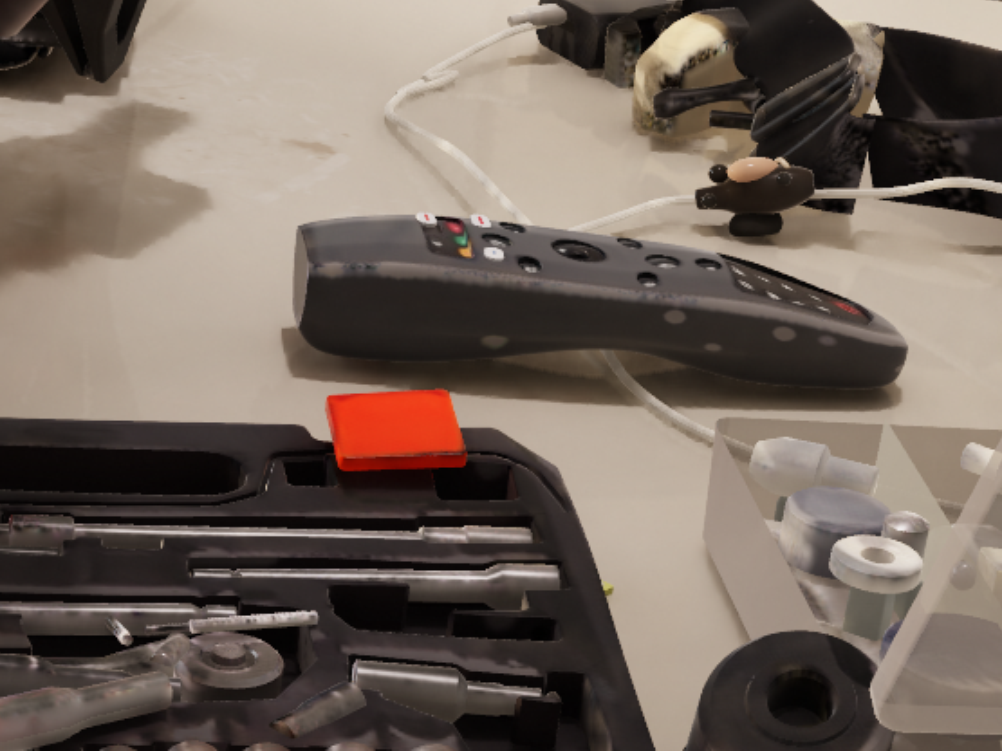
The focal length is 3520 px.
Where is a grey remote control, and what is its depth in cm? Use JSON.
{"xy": [659, 293], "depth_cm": 107.1}
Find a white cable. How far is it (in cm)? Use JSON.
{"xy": [426, 80], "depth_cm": 132.9}
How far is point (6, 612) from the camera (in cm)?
85.2
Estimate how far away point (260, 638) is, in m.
0.87
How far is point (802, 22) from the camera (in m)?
1.30
